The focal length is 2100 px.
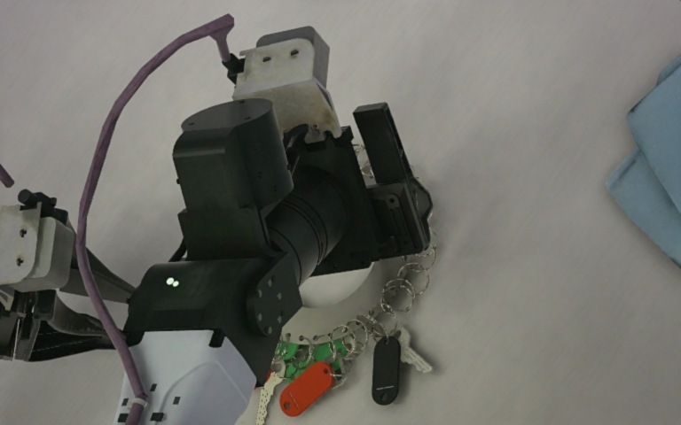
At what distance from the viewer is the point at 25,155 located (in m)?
1.682

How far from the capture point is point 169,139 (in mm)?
1620

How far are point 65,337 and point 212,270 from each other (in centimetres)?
30.7

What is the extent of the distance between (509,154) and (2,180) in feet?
1.168

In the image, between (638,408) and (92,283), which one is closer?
(92,283)

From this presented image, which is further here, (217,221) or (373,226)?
(373,226)

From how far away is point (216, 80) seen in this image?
5.315 ft

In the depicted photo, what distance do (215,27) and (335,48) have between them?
1.051 ft

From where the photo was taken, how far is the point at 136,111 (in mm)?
1646

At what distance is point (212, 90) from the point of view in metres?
1.618

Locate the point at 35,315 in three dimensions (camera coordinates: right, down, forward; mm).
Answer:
(-203, 69, 1400)

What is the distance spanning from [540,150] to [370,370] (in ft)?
0.635

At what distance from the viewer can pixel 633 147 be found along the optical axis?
142.9 centimetres

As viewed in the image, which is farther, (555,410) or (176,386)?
(555,410)

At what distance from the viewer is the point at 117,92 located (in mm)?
1662

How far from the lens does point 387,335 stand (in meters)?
1.449

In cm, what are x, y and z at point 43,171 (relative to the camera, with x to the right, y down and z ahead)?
(-23.5, -3.3, 166.7)

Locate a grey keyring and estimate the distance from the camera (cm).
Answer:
[303,325], 148.5 cm
